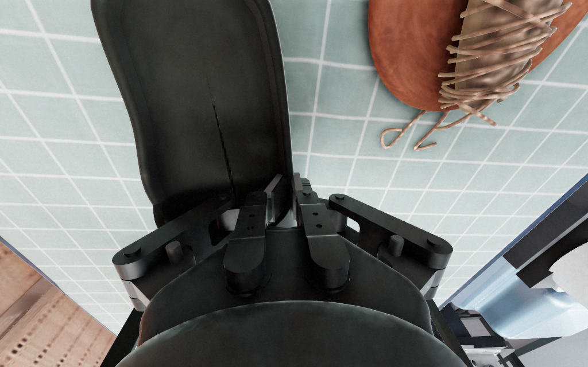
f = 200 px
From the surface at <169, 153>, how far is the surface at <33, 320> (centimeters)? 51.1
From the surface at <265, 331>, how far is the surface at <271, 109> (centimeters)? 11.7
From the surface at <51, 366>, how far is the surface at <7, 253> (centimeters)? 23.9
